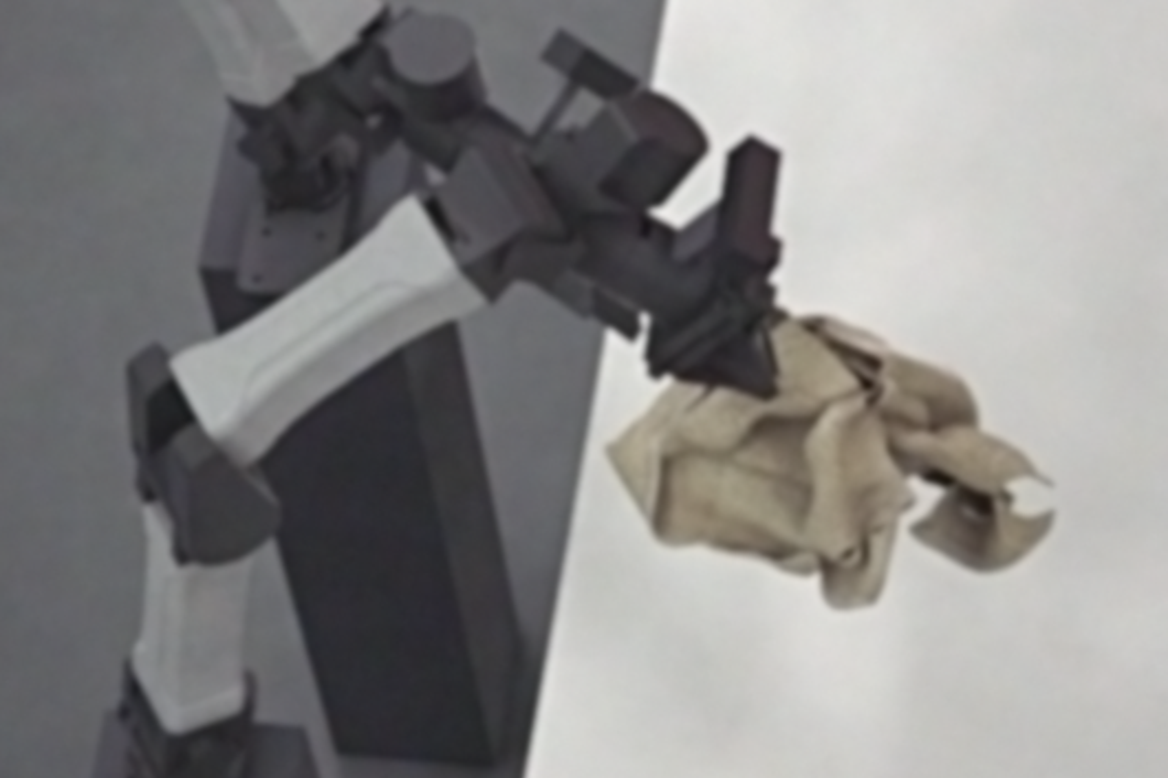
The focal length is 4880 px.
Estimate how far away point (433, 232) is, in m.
2.891
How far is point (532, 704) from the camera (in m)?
4.198
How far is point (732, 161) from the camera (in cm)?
294.5
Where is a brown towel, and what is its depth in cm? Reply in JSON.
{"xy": [836, 474], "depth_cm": 305.8}
